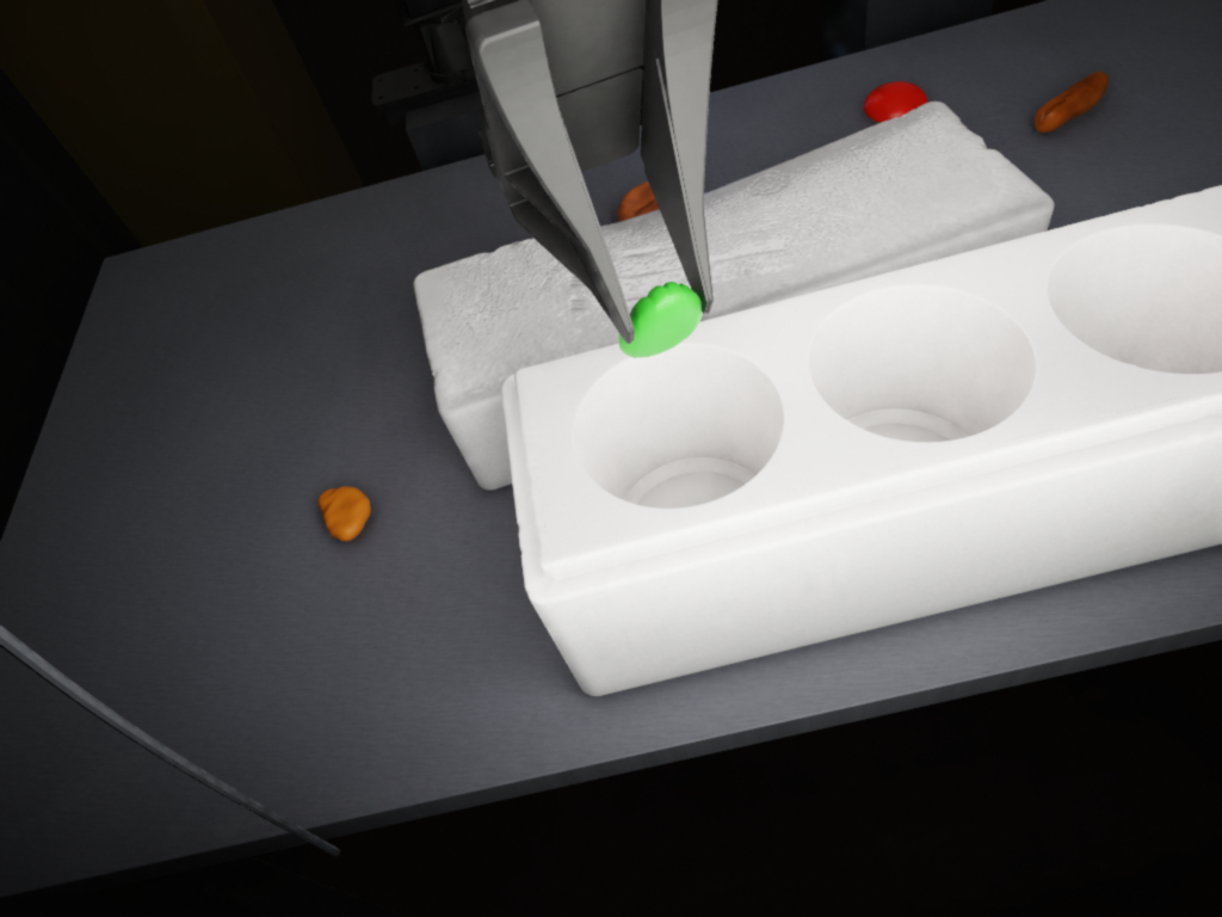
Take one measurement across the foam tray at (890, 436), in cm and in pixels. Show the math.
Actual span ≈ 17.7 cm
Opposite edges: (847, 283), (930, 614)
Span in the image = sqrt((930 - 847)^2 + (614 - 283)^2) = 341 px
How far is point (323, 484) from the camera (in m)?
0.571
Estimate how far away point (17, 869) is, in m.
0.443
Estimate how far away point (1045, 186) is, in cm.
61.5
